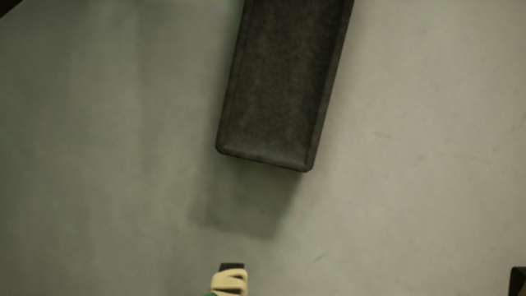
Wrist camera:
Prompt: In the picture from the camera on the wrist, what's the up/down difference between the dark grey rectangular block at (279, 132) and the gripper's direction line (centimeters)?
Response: up: 2.9

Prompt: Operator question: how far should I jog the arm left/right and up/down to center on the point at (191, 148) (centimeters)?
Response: left: 7.2, up: 1.5

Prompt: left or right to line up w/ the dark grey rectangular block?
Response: left

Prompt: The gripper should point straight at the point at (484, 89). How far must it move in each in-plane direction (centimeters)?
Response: right: 8.1, up: 4.8

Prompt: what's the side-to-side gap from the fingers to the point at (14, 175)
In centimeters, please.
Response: left: 17.1

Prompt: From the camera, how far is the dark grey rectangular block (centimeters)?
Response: 26.4

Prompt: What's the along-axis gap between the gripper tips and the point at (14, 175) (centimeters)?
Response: 14.1

